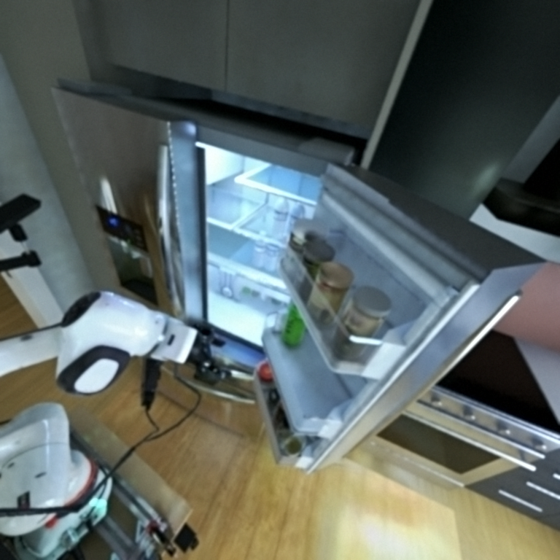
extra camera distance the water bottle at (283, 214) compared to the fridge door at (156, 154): 15.1 inches
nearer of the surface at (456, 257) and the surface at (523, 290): The surface at (456, 257)
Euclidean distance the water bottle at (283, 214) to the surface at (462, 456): 62.7 inches
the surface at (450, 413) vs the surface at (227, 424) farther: The surface at (227, 424)
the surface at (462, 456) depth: 51.5 inches
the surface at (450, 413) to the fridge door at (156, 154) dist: 64.2 inches
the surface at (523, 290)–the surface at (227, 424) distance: 76.1 inches
